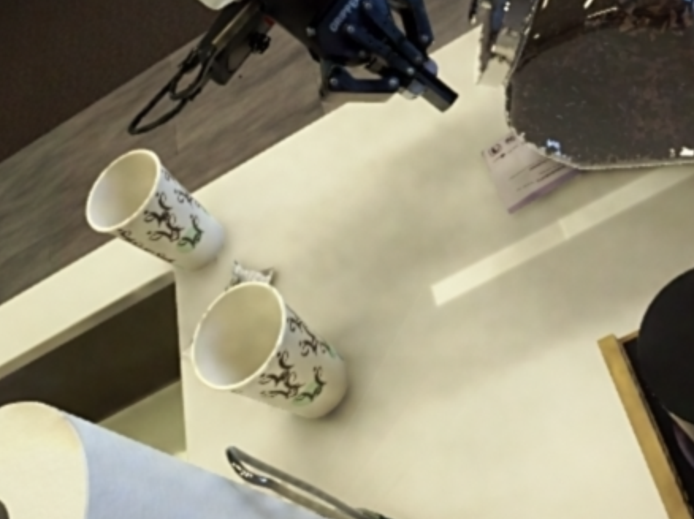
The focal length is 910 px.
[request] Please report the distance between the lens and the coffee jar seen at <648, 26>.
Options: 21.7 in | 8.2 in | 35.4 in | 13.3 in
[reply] 21.7 in
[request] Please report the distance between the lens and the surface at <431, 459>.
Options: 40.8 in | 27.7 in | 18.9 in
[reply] 27.7 in
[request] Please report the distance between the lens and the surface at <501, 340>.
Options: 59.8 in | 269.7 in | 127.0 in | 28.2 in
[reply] 28.2 in
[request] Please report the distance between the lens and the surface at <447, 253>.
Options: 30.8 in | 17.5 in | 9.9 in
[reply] 30.8 in
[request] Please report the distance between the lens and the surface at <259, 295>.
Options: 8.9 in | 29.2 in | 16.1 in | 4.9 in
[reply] 29.2 in
